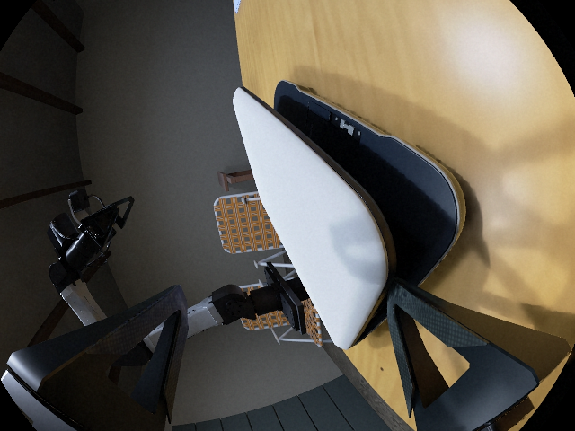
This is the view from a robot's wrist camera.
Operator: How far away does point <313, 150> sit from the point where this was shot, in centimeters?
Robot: Approximately 11 cm
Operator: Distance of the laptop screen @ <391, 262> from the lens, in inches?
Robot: Approximately 3 in
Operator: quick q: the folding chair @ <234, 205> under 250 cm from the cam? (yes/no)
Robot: Yes
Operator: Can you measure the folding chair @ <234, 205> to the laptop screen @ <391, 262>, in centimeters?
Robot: Approximately 163 cm
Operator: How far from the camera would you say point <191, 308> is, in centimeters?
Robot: Approximately 45 cm
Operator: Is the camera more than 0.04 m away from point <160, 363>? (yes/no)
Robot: Yes
